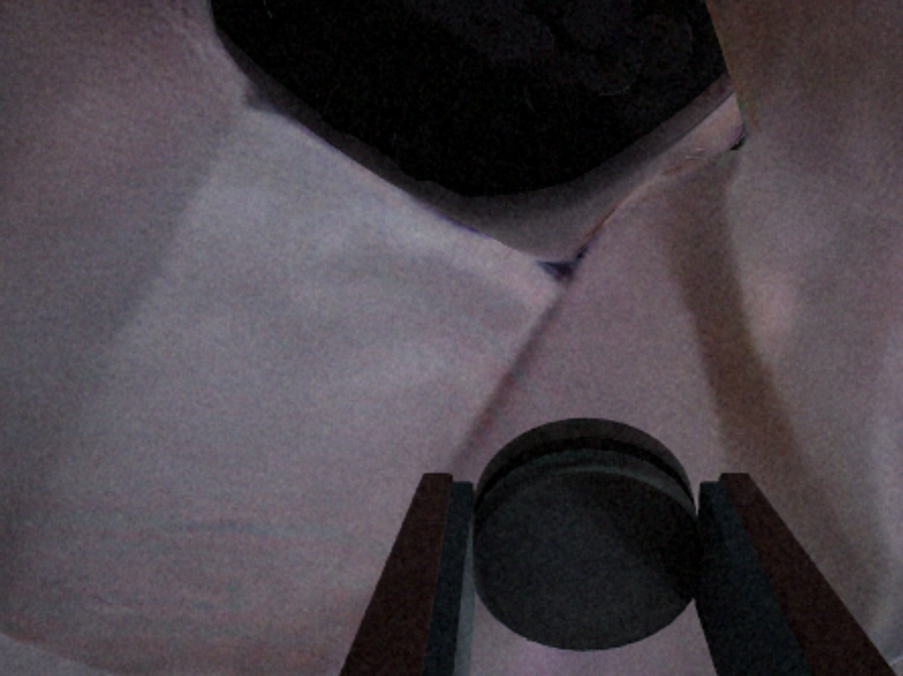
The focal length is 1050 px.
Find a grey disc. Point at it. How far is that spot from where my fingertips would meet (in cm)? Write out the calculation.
Where the fingertips would meet: pixel (585, 546), depth ≈ 14.9 cm
Grey disc: pixel (577, 573), depth ≈ 14.7 cm
Forward = object depth - fingertip depth = 14.7 - 14.9 = -0.2 cm
Right of the fingertips ≈ -0.1 cm
Down from the fingertips ≈ 0.3 cm
Straight-line distance = √(forward² + right² + down²) = √((-0.2)² + (-0.1)² + 0.3²) = 0.4 cm
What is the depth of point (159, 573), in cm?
23.6
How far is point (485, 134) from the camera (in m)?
0.52
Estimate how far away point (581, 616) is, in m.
0.15
